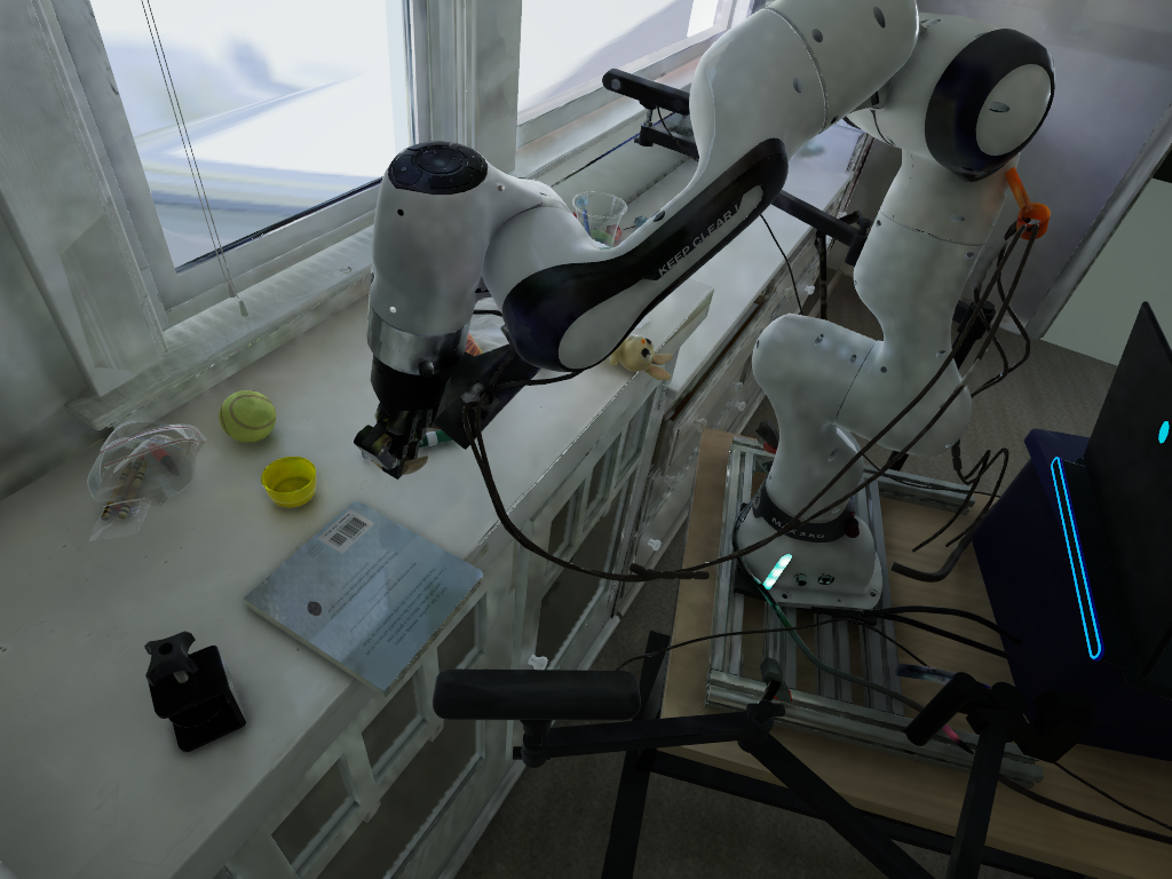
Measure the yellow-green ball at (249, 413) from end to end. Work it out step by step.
Actual span ≈ 6.2 cm
Opposite edges: (228, 435), (266, 397)
Span in the image = √((266 - 228)² + (435 - 397)²) = 54 px
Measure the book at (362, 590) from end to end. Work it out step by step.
Actual span ≈ 16.3 cm
Opposite edges: (320, 655), (404, 527)
Span in the image = √((404 - 320)² + (655 - 527)²) = 153 px
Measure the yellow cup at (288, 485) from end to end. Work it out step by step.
Actual span ≈ 6.1 cm
Opposite edges: (288, 456), (288, 507)
Span in the image = 507 - 456 = 51 px
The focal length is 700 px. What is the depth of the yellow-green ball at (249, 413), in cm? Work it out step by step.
Distance = focal length × actual span / span in the image = 700 × 6.2 / 54 = 80.4 cm
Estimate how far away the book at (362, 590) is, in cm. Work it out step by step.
Distance = focal length × actual span / span in the image = 700 × 16.3 / 153 = 74.6 cm
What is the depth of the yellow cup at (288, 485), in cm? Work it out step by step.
Distance = focal length × actual span / span in the image = 700 × 6.1 / 51 = 83.7 cm
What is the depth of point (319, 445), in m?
0.882
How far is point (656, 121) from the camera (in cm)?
183.6
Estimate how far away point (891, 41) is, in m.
0.550
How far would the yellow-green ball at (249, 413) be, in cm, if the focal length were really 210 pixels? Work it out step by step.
Distance = focal length × actual span / span in the image = 210 × 6.2 / 54 = 24.1 cm
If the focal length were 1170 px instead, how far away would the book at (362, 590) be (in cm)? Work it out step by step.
Distance = focal length × actual span / span in the image = 1170 × 16.3 / 153 = 124.6 cm
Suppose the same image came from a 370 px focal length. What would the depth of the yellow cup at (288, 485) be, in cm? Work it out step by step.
Distance = focal length × actual span / span in the image = 370 × 6.1 / 51 = 44.3 cm
